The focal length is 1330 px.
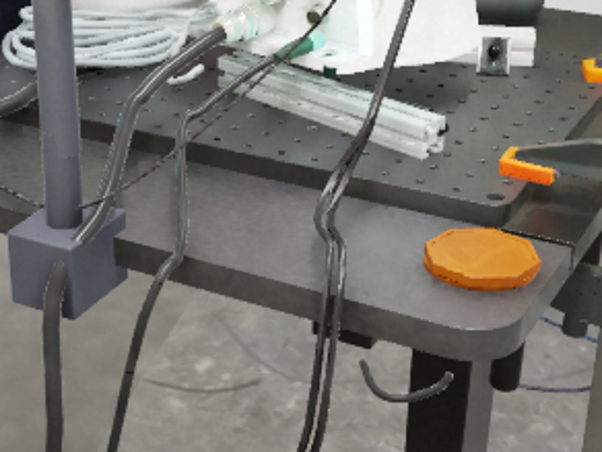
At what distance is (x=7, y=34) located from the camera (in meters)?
1.151

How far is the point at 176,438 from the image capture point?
2099 mm

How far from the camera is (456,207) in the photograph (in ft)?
2.892

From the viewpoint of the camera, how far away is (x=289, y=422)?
2.155m

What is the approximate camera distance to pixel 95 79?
1.064 metres

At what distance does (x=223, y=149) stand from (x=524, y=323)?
0.263m

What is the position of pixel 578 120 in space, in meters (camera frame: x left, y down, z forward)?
(-0.199, -0.077, 1.005)

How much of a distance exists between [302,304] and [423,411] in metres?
0.310

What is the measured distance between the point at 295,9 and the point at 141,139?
0.151 m

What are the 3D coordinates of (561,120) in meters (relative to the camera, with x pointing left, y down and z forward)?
(-0.188, -0.077, 1.004)

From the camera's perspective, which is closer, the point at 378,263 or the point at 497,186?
the point at 378,263

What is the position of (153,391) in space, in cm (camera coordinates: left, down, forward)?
(24.6, 27.6, 221.6)

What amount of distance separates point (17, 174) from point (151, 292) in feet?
0.654

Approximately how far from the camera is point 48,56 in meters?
0.777

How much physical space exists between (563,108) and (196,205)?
0.994 feet

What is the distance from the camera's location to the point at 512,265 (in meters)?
0.812

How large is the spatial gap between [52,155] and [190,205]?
123 millimetres

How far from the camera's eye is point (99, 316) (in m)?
2.426

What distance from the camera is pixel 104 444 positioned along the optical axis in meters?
2.075
